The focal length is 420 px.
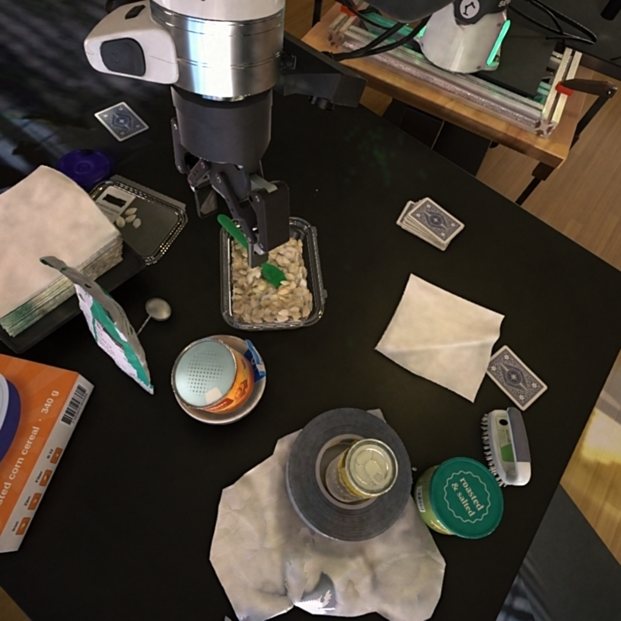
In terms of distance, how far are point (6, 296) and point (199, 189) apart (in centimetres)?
30.3

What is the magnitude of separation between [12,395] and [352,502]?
44.2 cm

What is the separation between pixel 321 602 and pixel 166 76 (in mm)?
538

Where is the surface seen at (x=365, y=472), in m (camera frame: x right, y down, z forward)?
(0.057, 0.167, 0.436)

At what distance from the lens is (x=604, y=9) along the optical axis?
103.6 cm

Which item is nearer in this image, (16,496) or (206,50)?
(206,50)

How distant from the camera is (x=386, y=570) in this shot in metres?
0.52

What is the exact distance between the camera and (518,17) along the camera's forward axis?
100.0 centimetres

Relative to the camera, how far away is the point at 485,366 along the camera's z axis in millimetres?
658

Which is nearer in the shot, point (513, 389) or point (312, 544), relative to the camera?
point (312, 544)

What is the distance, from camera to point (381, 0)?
0.849 ft

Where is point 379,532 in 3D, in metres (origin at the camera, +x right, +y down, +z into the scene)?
(0.081, 0.261, 0.496)

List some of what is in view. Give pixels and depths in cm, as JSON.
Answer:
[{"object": "white napkin", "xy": [447, 331], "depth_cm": 67.5}, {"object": "scrub brush", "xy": [509, 444], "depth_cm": 58.3}, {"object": "tin", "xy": [197, 373], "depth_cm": 51.3}, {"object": "grey round roll", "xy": [312, 509], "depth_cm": 49.9}]

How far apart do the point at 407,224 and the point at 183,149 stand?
0.47 m

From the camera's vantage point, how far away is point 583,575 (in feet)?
2.65

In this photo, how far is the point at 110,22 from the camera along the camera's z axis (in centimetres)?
28.7

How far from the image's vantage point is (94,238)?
58.3 centimetres

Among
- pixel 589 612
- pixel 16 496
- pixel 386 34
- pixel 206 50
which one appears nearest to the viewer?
pixel 206 50
